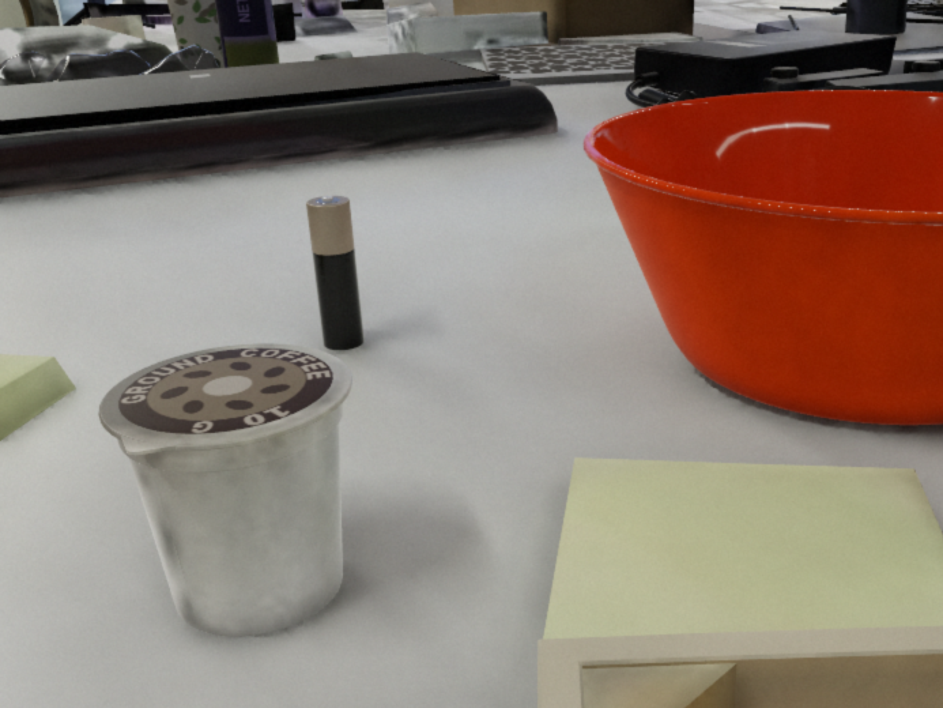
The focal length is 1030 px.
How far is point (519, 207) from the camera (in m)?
0.51
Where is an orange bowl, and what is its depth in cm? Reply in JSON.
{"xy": [762, 241], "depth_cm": 24.5}
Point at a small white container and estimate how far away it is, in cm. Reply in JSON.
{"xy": [202, 473], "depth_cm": 18.5}
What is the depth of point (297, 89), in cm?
69.0
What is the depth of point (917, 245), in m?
0.23
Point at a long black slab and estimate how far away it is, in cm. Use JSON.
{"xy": [263, 108], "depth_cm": 63.0}
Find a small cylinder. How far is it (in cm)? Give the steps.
Pixel: (328, 260)
Endpoints: (327, 196), (345, 349)
Apparent size = √((345 - 327)² + (349 - 196)²) = 154 px
Actual size ≈ 5.0 cm
Depth = focal length × actual size / apparent size = 1030 × 5.0 / 154 = 33.4 cm
